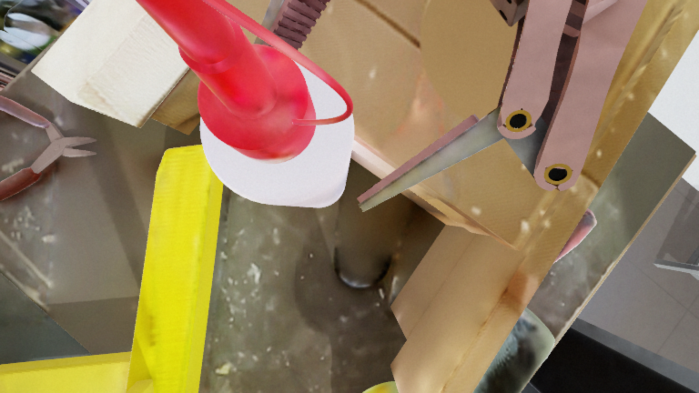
* **the red-handled pliers near column 52, row 150 distance from the surface at column 639, row 120:** 511 mm
* **the red-handled pliers near column 52, row 150 depth:** 243 mm
* **more distant: the surface at column 391, row 190 or the surface at column 304, row 52:** the surface at column 304, row 52
* **dist the surface at column 588, row 226 to the surface at column 593, row 339:** 283 mm
* **the surface at column 588, row 226 or the surface at column 184, row 365 farther away:** the surface at column 588, row 226
* **range to the surface at column 517, row 116:** 66 mm
* **depth at the surface at column 593, row 339:** 372 mm
